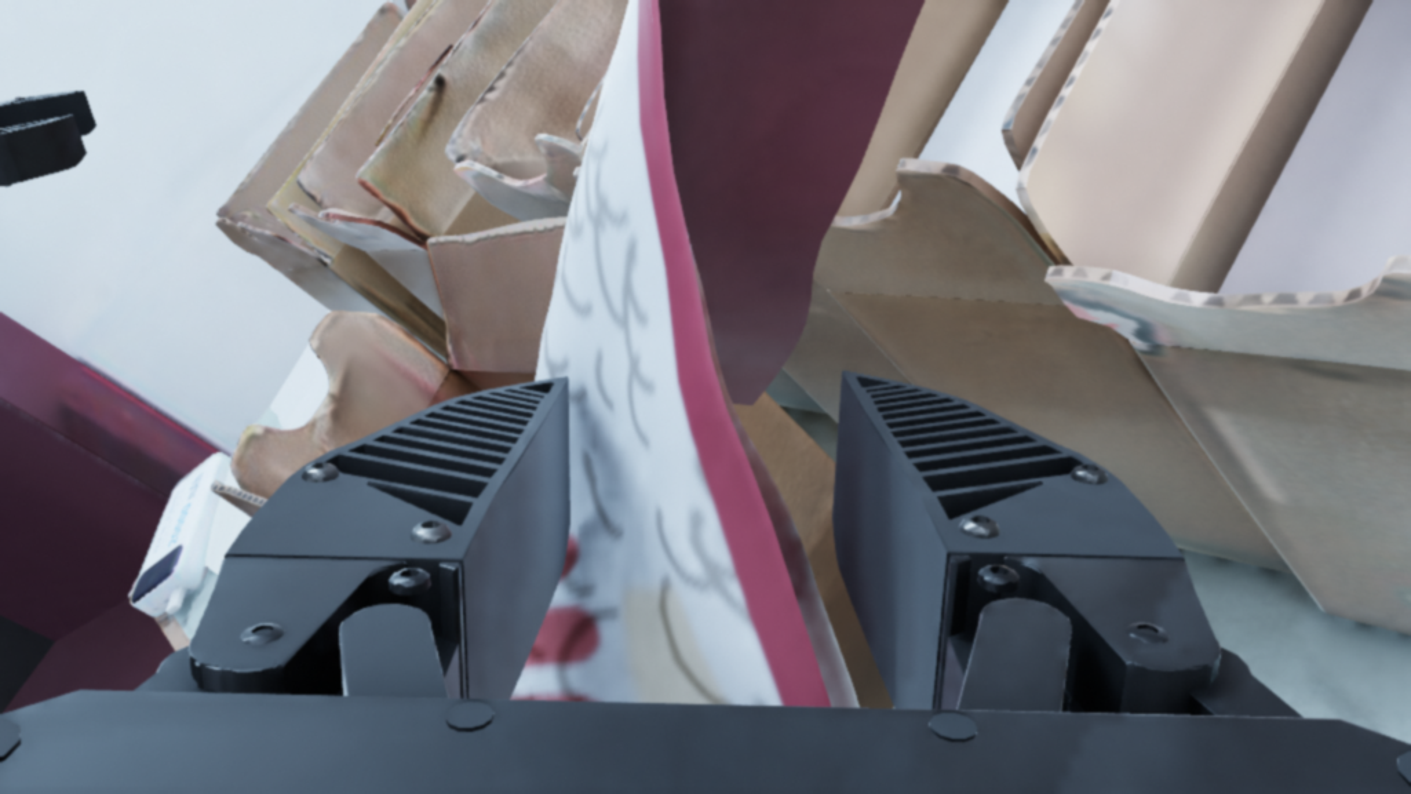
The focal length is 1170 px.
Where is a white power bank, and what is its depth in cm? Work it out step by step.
Location: (189, 525)
Edge pixels: (156, 617), (221, 452)
Size in pixels = √((221 - 156)² + (617 - 452)²) = 177 px
Actual size ≈ 15.3 cm
Distance = focal length × actual size / size in pixels = 1170 × 15.3 / 177 = 101.1 cm
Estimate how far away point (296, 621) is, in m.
0.097
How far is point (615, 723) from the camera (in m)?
0.059
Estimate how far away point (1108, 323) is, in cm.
27.7
